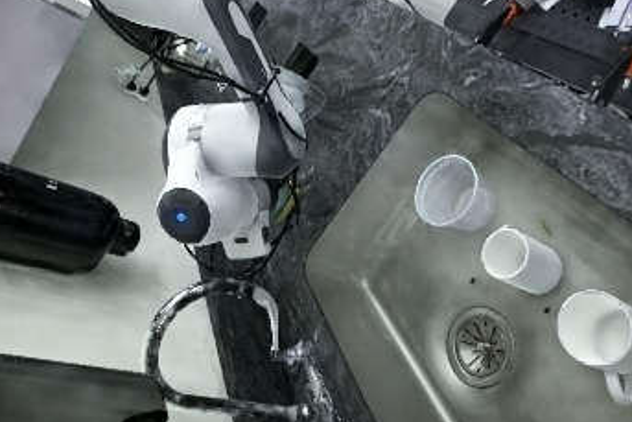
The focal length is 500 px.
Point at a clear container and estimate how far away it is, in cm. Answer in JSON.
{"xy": [433, 196], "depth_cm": 84.0}
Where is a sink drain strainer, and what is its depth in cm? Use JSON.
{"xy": [479, 345], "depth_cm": 73.2}
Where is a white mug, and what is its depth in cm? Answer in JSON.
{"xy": [540, 260], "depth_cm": 63.7}
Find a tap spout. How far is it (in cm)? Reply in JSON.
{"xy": [203, 406], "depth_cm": 57.4}
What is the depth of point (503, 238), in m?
0.679
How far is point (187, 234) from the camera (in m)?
0.585
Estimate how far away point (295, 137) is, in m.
0.605
